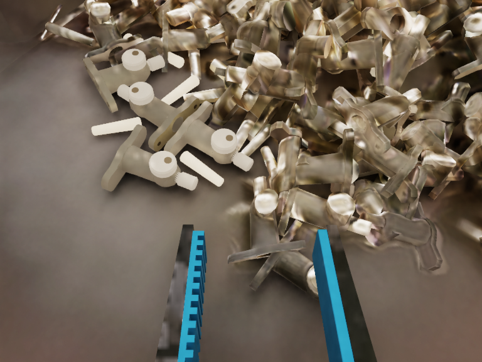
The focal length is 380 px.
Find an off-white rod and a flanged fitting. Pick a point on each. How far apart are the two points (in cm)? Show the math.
Off-white rod: at (98, 130), depth ≈ 20.5 cm
Flanged fitting: at (294, 269), depth ≈ 16.8 cm
Offset in the image plane ≈ 11.9 cm
Depth offset = 20.5 - 16.8 = 3.7 cm
Straight-line distance = √(offset in the image plane² + depth offset²) = √(11.9² + 3.7²) = 12.5 cm
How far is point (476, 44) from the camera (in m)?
0.199
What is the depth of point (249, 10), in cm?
22.0
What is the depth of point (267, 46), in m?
0.198
